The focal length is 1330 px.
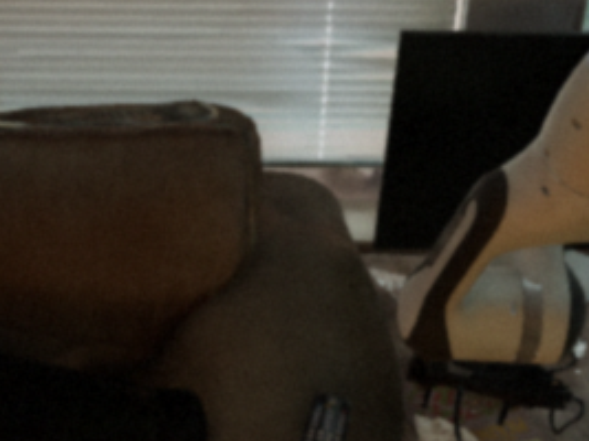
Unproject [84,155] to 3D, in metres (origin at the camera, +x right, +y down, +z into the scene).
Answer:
(-0.263, -0.082, 1.662)

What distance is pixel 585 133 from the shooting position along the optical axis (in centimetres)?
108.4

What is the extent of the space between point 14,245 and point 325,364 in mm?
417

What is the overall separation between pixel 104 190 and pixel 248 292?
222 mm

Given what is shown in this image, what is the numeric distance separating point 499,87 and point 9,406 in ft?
2.352

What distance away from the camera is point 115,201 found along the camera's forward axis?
1654mm

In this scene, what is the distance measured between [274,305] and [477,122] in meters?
0.349

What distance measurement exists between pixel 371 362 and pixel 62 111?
513 millimetres

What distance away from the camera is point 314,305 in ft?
5.486

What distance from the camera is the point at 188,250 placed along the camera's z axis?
166.5cm

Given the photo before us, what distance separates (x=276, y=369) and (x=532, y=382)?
309mm

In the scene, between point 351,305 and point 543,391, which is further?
point 351,305

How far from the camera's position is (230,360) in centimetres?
159.4

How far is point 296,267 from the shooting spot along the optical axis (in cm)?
173.0

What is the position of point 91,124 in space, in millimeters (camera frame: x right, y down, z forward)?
(-258, -122, 1686)

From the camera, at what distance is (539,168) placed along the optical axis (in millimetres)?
1152

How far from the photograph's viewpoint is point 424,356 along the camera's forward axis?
1.331m

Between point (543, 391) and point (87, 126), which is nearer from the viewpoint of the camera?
point (543, 391)

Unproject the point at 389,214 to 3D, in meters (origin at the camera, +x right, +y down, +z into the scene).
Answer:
(0.128, -0.007, 1.804)

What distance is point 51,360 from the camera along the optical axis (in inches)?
66.87
